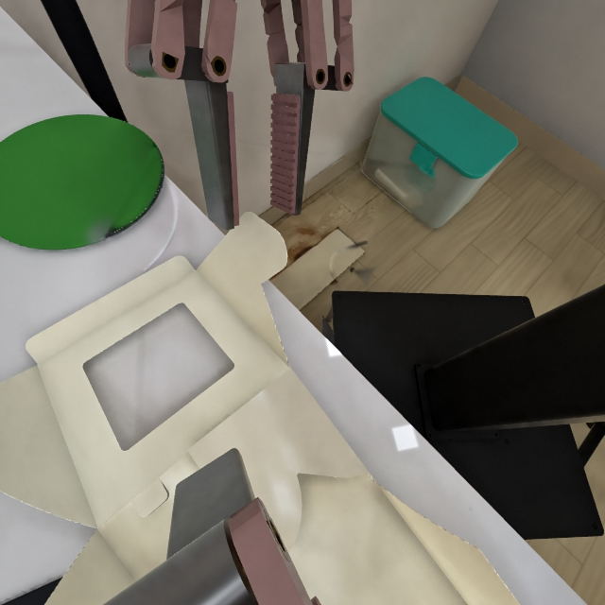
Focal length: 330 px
the pale beige rectangular slab seen at 337,244 distance from the translucent plastic bin seen at 406,157 (meters): 0.425
range to the pale beige rectangular slab seen at 337,244 (meters): 1.324
depth to the spot at pixel 359,245 (meters): 1.344
the spot at pixel 417,85 vs the spot at pixel 229,281 farther: spot at pixel 417,85
less depth (the translucent plastic bin seen at 406,157 vs the spot at pixel 328,445): spot at pixel 328,445
the teal bin lid seen at 488,140 distance from lens (meters): 1.205
